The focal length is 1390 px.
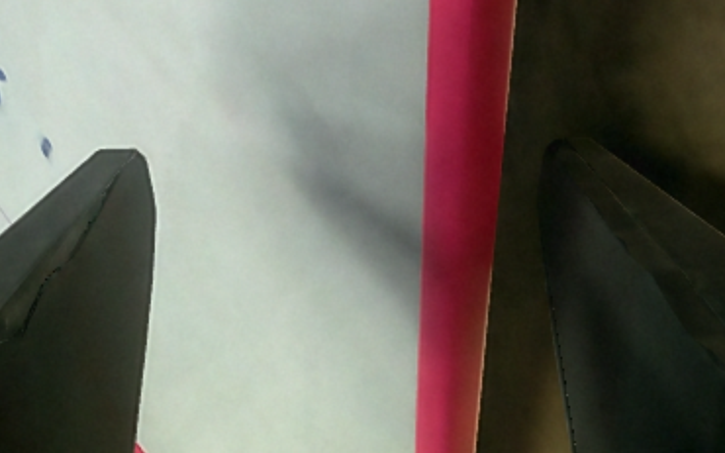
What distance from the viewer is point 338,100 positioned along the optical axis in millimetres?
136

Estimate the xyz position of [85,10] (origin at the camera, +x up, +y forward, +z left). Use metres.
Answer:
(0.029, 0.188, 0.038)

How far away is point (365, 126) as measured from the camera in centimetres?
13.4

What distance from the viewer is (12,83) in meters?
0.241

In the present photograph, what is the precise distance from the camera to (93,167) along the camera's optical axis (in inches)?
5.38

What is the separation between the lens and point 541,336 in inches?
6.86

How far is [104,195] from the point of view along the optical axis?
0.128 metres

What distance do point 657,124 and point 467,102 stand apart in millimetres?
35

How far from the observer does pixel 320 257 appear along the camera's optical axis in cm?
16.1

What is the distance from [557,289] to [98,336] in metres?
0.047

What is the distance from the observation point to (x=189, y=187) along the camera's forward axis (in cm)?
18.8

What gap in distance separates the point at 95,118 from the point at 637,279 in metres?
0.123

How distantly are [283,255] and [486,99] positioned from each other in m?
0.060

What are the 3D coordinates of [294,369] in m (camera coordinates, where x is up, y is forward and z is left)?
(-0.019, 0.189, 0.009)

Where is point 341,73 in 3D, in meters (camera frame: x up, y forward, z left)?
(0.015, 0.132, 0.002)

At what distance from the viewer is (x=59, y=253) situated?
0.365 ft

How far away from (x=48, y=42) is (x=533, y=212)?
8.6 cm

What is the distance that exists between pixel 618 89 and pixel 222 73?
1.76 inches
